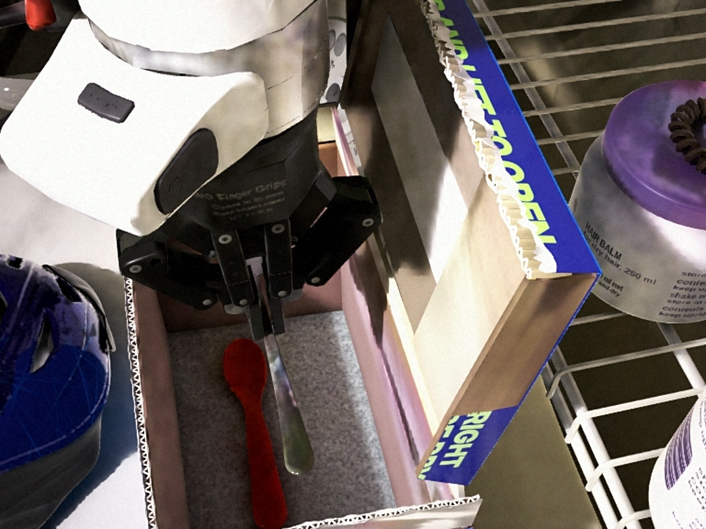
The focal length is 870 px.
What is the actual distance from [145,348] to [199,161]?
0.861 feet

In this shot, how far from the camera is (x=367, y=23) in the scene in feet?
1.744

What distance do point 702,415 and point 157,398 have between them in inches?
13.80

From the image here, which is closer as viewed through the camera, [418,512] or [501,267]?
[501,267]

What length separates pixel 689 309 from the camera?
1.403 feet

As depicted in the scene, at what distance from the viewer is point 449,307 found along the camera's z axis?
0.411 m

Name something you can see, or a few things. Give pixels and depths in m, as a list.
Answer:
- orange-red spoon (267, 486): 0.644 m

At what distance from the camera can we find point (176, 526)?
0.542 m

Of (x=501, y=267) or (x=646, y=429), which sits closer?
(x=501, y=267)

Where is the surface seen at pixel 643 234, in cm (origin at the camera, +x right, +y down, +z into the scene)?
(13.5, -1.4, 40.1)

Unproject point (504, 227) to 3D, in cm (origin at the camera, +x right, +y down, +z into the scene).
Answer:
(6.2, -1.5, 35.4)

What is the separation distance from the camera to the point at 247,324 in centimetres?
74.5

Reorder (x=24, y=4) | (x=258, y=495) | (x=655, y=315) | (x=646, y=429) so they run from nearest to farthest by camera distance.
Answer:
(x=24, y=4), (x=655, y=315), (x=258, y=495), (x=646, y=429)

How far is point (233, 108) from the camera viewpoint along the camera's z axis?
11.67 inches

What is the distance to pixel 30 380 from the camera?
2.029 ft

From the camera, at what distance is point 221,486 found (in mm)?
654

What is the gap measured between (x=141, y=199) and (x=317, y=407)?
441mm

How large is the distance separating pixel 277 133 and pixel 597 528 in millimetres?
429
